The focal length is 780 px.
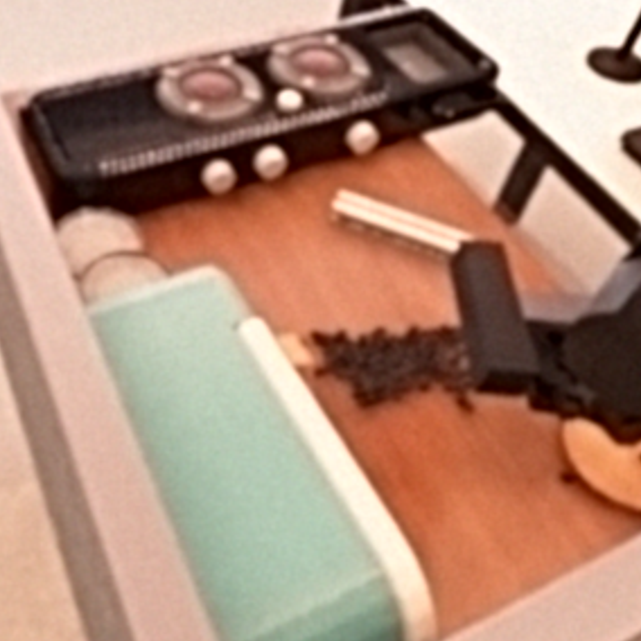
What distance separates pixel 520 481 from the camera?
0.570m

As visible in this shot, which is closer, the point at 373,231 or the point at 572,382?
the point at 572,382

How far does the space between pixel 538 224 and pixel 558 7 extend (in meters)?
0.887

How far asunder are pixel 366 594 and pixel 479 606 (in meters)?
0.189

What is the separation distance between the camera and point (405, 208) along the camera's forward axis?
2.347ft

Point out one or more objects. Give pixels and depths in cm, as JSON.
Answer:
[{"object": "white grooved rail", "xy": [364, 211], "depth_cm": 67.9}, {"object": "dark toy stove", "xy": [362, 71], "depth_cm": 71.6}]

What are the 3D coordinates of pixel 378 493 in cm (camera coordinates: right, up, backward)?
(3.3, -11.1, -54.2)

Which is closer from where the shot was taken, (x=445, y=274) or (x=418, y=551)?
(x=418, y=551)

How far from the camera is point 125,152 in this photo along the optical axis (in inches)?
24.01

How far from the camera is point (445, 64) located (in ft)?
2.670

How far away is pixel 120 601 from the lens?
0.235m

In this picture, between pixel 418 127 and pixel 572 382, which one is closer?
pixel 572 382

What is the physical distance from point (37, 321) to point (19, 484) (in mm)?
1047

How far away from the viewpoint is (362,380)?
1.930 feet

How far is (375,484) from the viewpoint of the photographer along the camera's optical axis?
546 millimetres

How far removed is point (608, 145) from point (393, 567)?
0.596 metres

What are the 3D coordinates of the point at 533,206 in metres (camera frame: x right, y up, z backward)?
(0.465, 0.267, -1.864)

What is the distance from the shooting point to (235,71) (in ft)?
2.285
